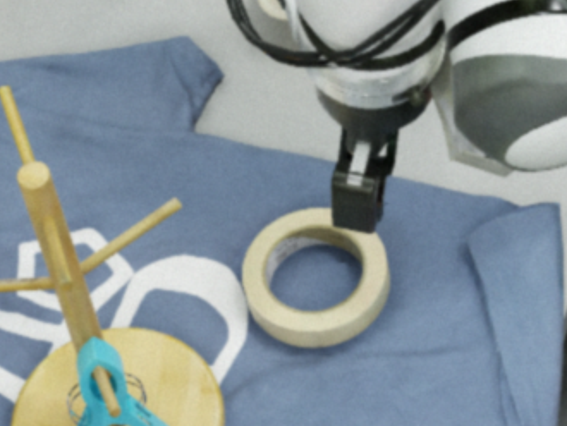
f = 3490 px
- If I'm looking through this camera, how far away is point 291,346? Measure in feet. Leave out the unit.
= 8.8
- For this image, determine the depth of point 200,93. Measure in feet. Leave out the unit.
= 9.3
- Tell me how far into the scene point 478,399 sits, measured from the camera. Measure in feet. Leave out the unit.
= 8.7
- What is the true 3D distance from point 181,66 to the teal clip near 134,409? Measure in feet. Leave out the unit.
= 1.2
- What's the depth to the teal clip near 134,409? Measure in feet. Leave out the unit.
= 8.5
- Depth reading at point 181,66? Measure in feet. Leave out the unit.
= 9.3
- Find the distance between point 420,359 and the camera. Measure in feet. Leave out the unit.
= 8.7
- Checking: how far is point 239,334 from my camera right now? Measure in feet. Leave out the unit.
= 8.8
